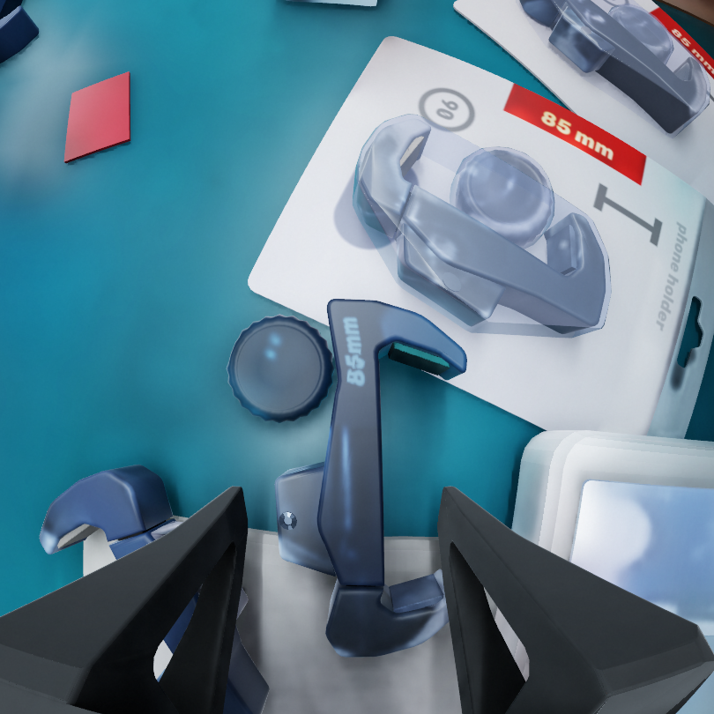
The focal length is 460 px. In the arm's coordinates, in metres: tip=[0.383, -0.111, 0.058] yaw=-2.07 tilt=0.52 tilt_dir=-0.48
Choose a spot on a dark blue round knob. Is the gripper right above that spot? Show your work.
Dark blue round knob: at (279, 376)
Spot straight below the gripper: (343, 495)
Offset right in the picture ≈ -0.018 m
Offset up in the picture ≈ 0.035 m
Picture right, in the arm's axes = (cos(yaw), sin(yaw)) = (cos(-2.07), sin(-2.07)) = (-0.479, -0.878)
Picture up, in the arm's axes = (-sin(yaw), cos(yaw)) = (0.878, -0.479)
Move = offset right × picture right + offset up × picture up = -0.018 × (-0.479, -0.878) + 0.035 × (0.878, -0.479) = (0.039, -0.001) m
Target = tip + move = (0.383, -0.111) + (0.039, -0.001) = (0.422, -0.112) m
Distance to move = √(0.039² + (-0.001)²) = 0.039 m
Lined up (within 0.02 m)? 0.039 ≥ 0.02, so no
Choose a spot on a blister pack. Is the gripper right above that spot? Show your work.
Blister pack: at (537, 233)
Spot straight below the gripper: (343, 495)
Offset right in the picture ≈ 0.057 m
Offset up in the picture ≈ 0.075 m
Picture right, in the arm's axes = (cos(yaw), sin(yaw)) = (cos(-2.07), sin(-2.07)) = (-0.479, -0.878)
Picture up, in the arm's axes = (-sin(yaw), cos(yaw)) = (0.878, -0.479)
Move = offset right × picture right + offset up × picture up = 0.057 × (-0.479, -0.878) + 0.075 × (0.878, -0.479) = (0.039, -0.086) m
Target = tip + move = (0.383, -0.111) + (0.039, -0.086) = (0.422, -0.197) m
Distance to move = √(0.039² + (-0.086)²) = 0.094 m
Lined up (within 0.02 m)? 0.094 ≥ 0.02, so no
